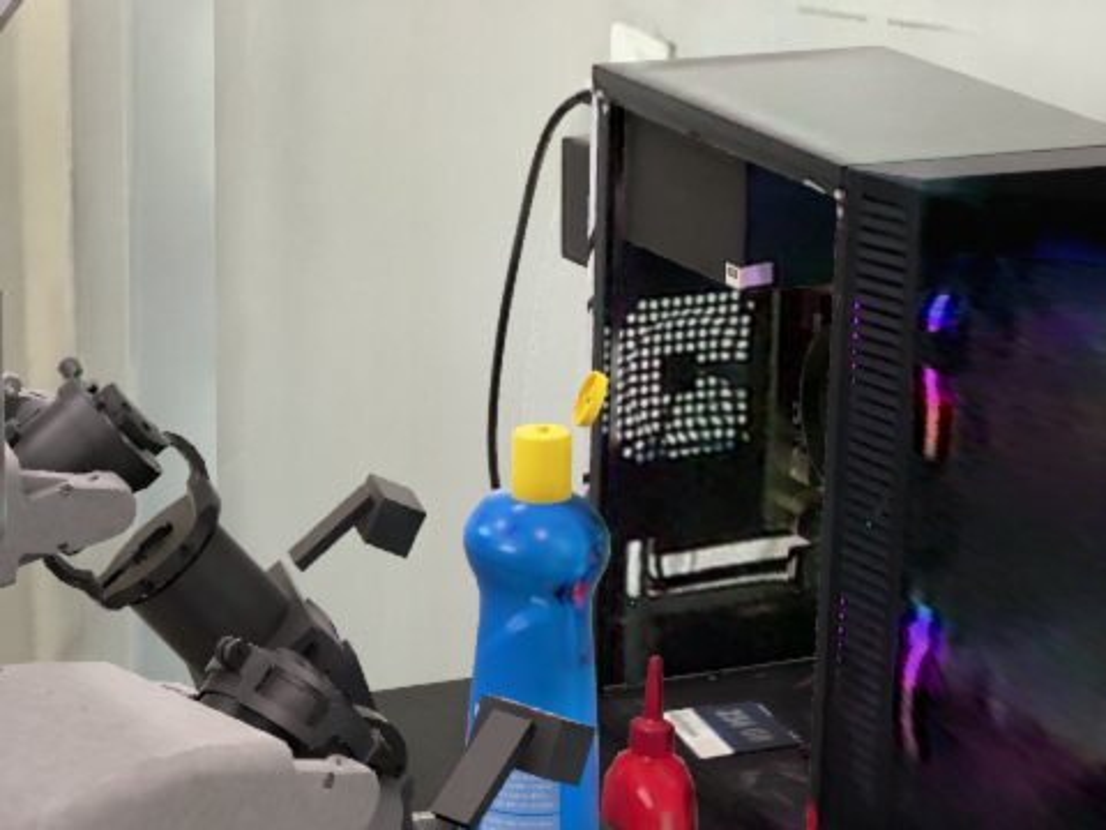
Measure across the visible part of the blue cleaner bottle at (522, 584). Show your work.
True size ≈ 5.3 cm
Edge pixels: (477, 585), (596, 584)
Size in pixels = √((596 - 477)² + (585 - 584)²) = 119 px
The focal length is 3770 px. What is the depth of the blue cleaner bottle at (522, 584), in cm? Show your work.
Depth = focal length × true size / size in pixels = 3770 × 5.3 / 119 = 167.9 cm
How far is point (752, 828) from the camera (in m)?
1.868
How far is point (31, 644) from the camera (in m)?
3.116
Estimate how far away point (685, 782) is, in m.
1.734
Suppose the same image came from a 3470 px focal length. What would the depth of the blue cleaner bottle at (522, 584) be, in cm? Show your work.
Depth = focal length × true size / size in pixels = 3470 × 5.3 / 119 = 154.5 cm
